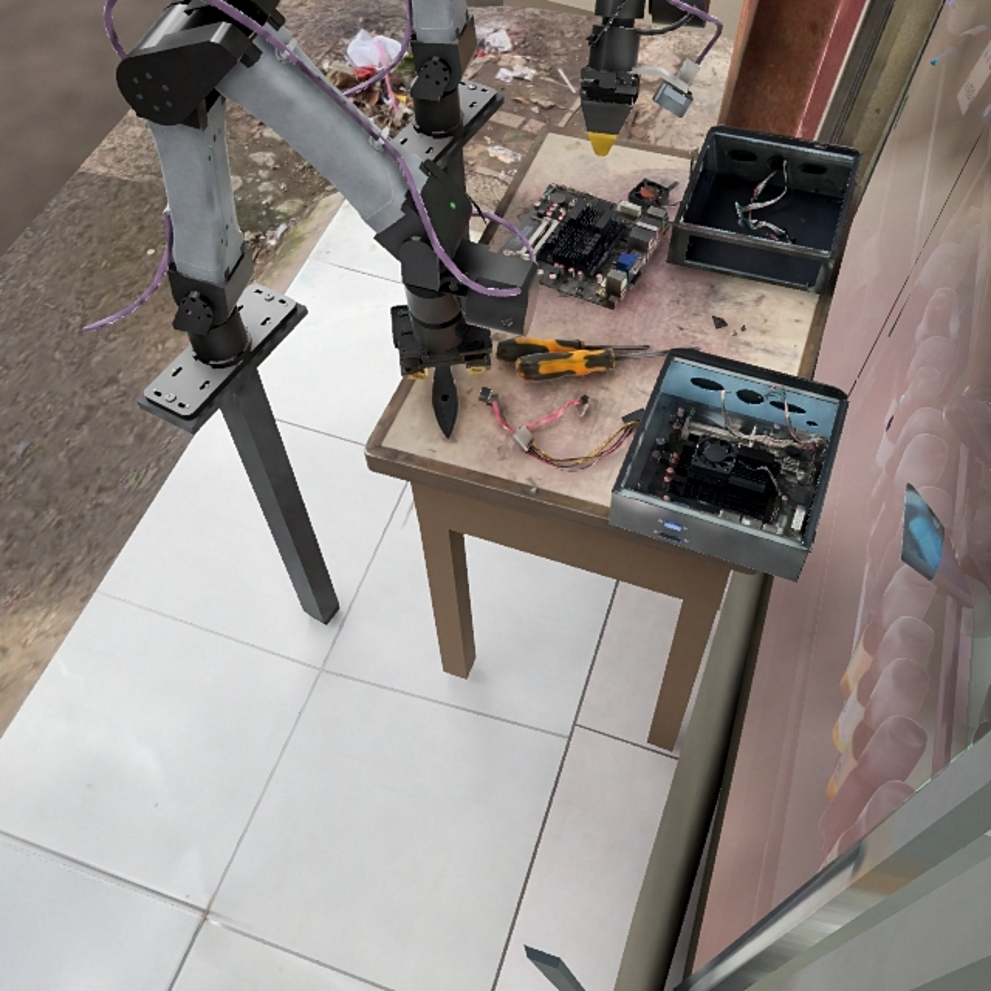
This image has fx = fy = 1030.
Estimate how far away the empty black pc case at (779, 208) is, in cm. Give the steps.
True size: about 18.8 cm
Opposite edges: (686, 190), (845, 222)
Size in the image = sqrt((845 - 686)^2 + (222 - 190)^2) = 162 px
Depth = focal length * true size / size in the image = 1030 * 18.8 / 162 = 119.5 cm
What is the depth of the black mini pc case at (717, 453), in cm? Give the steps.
True size: about 19.1 cm
Opposite edges: (636, 428), (826, 488)
Size in the image = sqrt((826 - 636)^2 + (488 - 428)^2) = 199 px
Depth = focal length * true size / size in the image = 1030 * 19.1 / 199 = 98.9 cm
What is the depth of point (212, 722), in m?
1.59
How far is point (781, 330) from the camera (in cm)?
118.9
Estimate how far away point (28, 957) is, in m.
1.40
